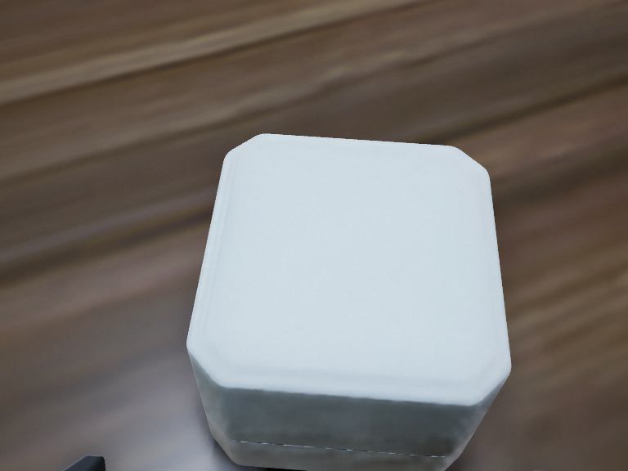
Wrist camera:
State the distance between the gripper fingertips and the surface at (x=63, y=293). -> Approx. 7.5 cm.
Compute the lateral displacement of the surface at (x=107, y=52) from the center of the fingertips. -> Left: 6.6 cm.
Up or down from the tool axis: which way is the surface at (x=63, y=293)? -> Up.
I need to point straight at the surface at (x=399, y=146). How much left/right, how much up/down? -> Right: 1.5 cm, then up: 4.9 cm.
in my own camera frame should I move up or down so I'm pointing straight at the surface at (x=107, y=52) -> Up.
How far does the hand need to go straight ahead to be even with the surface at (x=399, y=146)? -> Approx. 3.6 cm.
